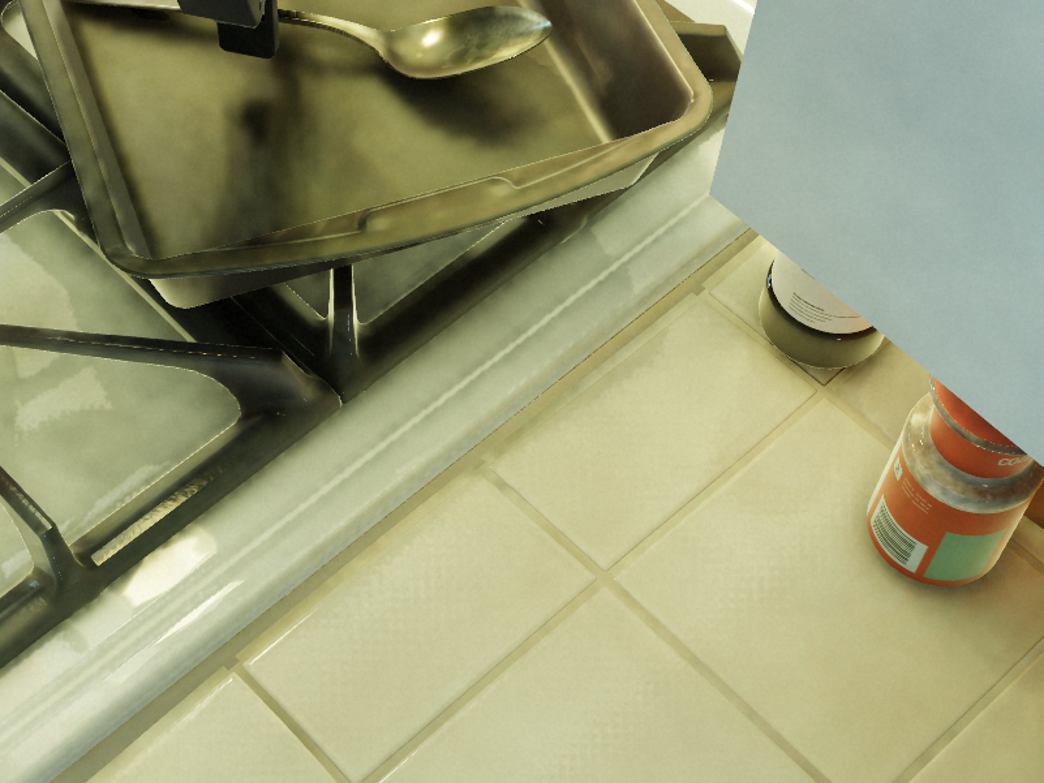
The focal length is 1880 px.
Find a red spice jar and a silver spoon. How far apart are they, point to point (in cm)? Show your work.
Red spice jar: at (915, 519), depth: about 59.5 cm
Silver spoon: at (493, 38), depth: about 70.2 cm
Offset in the image plane: about 21.4 cm
Depth offset = 70.2 - 59.5 = 10.7 cm
Total distance = sqrt(offset in the image plane^2 + depth offset^2) = sqrt(21.4^2 + 10.7^2) = 23.9 cm
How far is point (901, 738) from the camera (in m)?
0.59
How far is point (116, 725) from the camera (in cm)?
59.4
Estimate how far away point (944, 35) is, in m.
0.38
